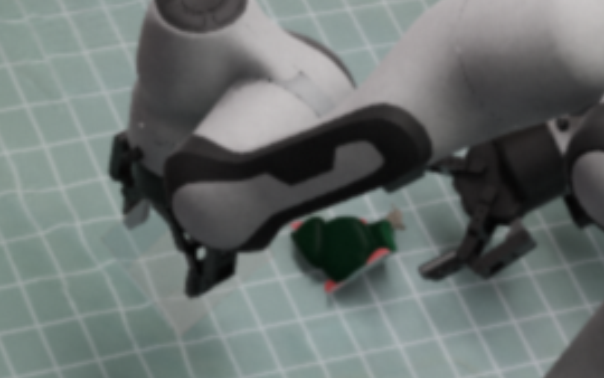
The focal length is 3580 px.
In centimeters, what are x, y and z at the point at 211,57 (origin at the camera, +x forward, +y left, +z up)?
(271.2, 6.8, 10.0)

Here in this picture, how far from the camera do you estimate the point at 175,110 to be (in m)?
2.761

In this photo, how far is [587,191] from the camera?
242.5 centimetres

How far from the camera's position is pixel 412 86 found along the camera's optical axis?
255.1 centimetres

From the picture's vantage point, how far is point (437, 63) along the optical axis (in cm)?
254.0

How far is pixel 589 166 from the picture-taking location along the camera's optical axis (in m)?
2.415

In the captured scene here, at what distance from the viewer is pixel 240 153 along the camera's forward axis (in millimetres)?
2653

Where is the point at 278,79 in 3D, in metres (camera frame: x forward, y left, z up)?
(2.714, 0.018, 0.083)

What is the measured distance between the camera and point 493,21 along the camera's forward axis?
98.48 inches

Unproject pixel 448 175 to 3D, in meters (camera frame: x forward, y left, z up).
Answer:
(3.205, -0.131, 0.012)

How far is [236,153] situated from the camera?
265.6cm

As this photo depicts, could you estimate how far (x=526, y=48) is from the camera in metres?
2.480
